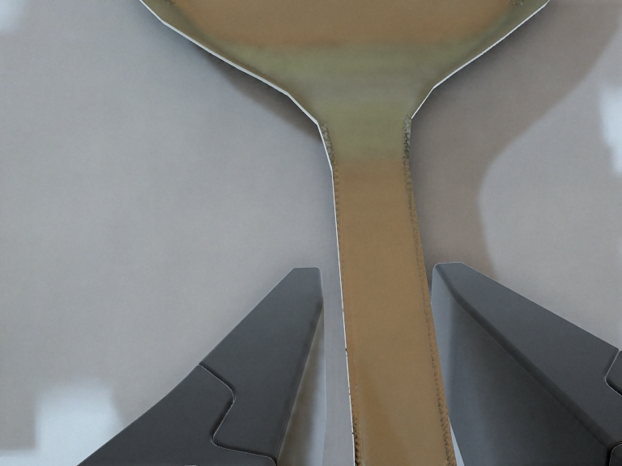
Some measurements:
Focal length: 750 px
pixel column 524, row 311 camera depth: 3 inches
direct distance pixel column 578, row 48–pixel column 74, row 376: 4 inches
camera proximity pixel column 369, row 434 vs pixel column 443, row 195: Pixel column 369, row 434
camera depth of pixel column 458, row 4: 5 inches
pixel column 578, row 48 distance from viewpoint: 6 inches
pixel column 369, row 434 → pixel column 524, row 311 length: 1 inch
